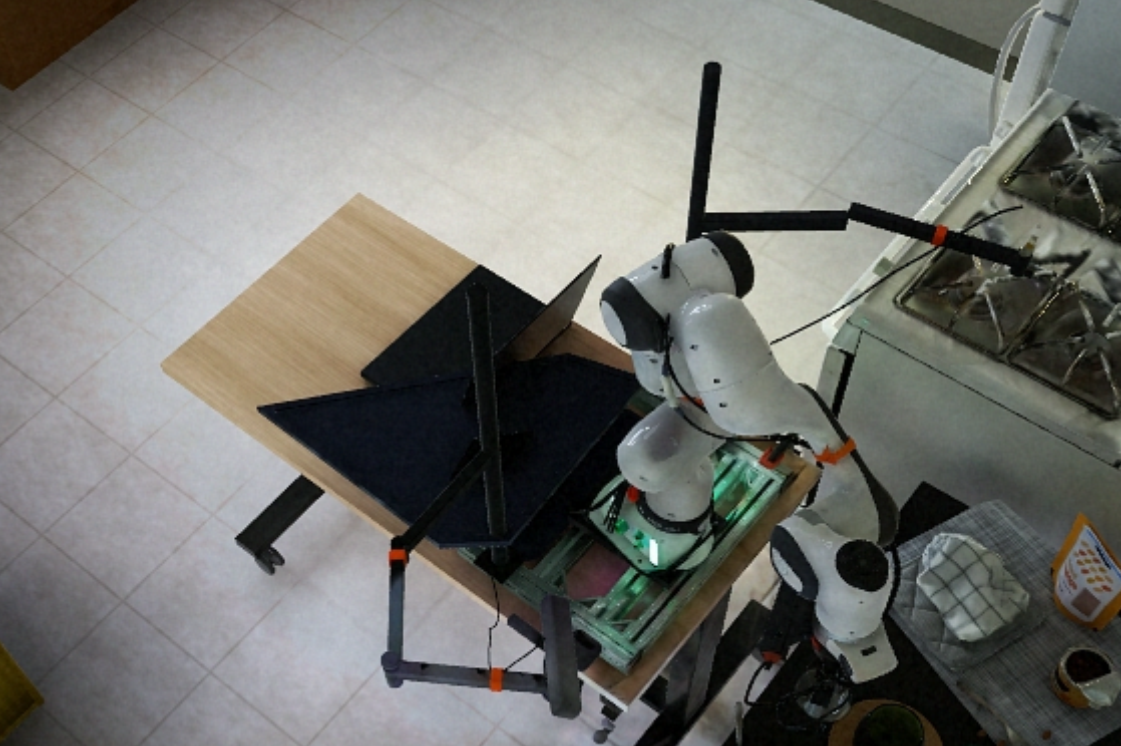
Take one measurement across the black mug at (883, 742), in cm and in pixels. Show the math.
Physical span: about 10.8 cm
Edge pixels: (852, 742), (924, 742)
Span in pixels = 924 - 852 = 72 px
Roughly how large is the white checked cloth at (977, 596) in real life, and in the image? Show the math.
Physical span: about 19.4 cm
Edge pixels: (933, 539), (1006, 633)
Span in pixels = sqrt((1006 - 933)^2 + (633 - 539)^2) = 119 px
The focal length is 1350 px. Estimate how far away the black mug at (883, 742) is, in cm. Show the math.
Distance = focal length * physical span / span in pixels = 1350 * 10.8 / 72 = 202.5 cm
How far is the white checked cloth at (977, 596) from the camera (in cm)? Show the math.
Distance = focal length * physical span / span in pixels = 1350 * 19.4 / 119 = 220.1 cm
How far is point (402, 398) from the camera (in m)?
2.511
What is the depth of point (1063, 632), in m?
2.297
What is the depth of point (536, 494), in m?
2.380
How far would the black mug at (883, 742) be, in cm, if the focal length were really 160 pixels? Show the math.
Distance = focal length * physical span / span in pixels = 160 * 10.8 / 72 = 24.0 cm
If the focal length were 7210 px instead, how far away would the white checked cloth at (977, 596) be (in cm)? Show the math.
Distance = focal length * physical span / span in pixels = 7210 * 19.4 / 119 = 1175.4 cm
